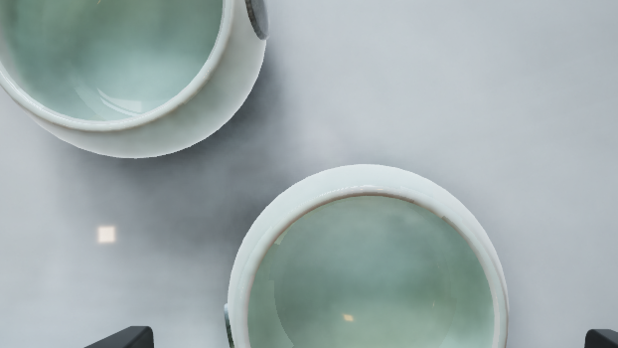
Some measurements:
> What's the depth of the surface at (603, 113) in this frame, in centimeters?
14.8 centimeters
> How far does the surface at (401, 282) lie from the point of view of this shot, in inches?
5.7 inches
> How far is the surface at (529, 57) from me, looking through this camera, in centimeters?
14.9 centimeters
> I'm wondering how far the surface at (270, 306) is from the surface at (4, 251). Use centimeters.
8.1 centimeters
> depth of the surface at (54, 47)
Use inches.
5.7 inches
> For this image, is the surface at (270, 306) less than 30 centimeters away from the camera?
yes
